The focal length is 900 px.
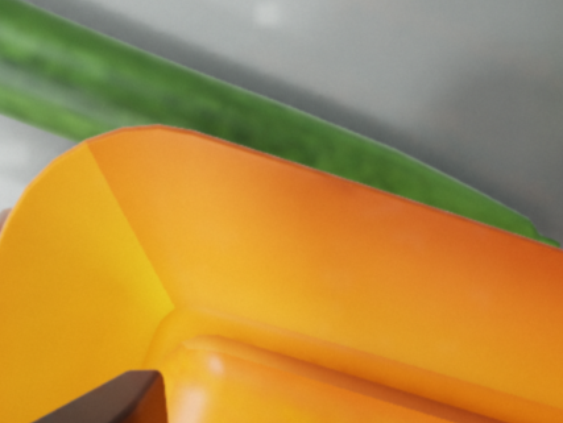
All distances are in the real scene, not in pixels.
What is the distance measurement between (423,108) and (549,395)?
12.0 centimetres

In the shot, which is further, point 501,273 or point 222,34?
point 222,34

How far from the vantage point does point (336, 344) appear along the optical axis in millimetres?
167

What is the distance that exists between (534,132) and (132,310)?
16.1cm

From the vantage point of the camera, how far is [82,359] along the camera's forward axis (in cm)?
15.5

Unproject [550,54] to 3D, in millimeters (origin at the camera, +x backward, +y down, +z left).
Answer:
(-273, -48, -83)

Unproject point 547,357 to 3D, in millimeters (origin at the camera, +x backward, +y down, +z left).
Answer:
(-164, 27, -50)

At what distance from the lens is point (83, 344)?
0.154m

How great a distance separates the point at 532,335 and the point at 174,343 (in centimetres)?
6.5

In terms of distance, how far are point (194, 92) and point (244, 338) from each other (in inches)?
3.50

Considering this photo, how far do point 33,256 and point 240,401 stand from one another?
0.044 meters

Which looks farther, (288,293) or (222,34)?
(222,34)

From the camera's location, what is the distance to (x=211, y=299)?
163 millimetres

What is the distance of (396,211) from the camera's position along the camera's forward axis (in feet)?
0.481

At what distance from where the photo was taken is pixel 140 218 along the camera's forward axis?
0.493 feet

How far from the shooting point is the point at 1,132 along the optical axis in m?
0.255

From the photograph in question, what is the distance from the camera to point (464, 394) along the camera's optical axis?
0.559 feet

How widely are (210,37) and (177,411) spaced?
13.1 centimetres

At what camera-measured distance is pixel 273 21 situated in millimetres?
262

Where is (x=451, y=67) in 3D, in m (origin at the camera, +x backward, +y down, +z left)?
(-0.270, -0.043, -0.051)
